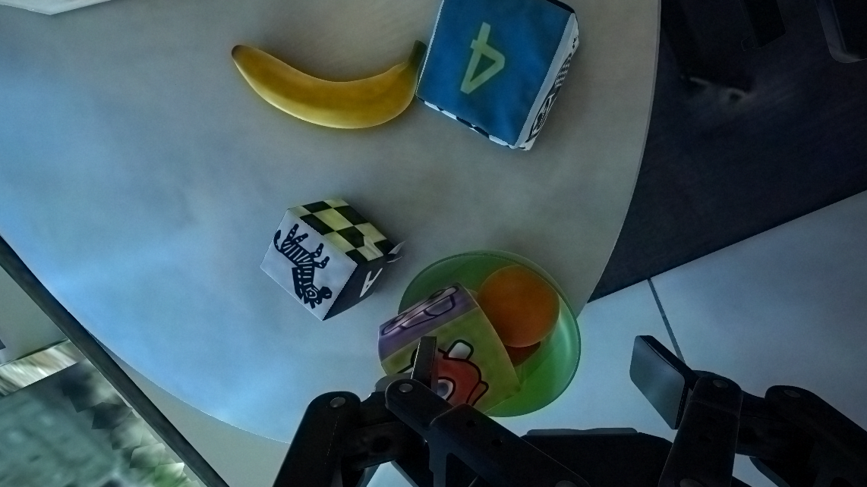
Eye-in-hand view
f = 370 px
the zebra cube seen at [323, 249] lateral side relative to the gripper ... Left
the yellow banana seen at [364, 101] lateral side relative to the gripper ... Left
the plush cube seen at [480, 21] lateral side relative to the gripper ... Left
pixel [453, 303] lateral side relative to the gripper ... Left
pixel [576, 143] lateral side relative to the gripper ... Right
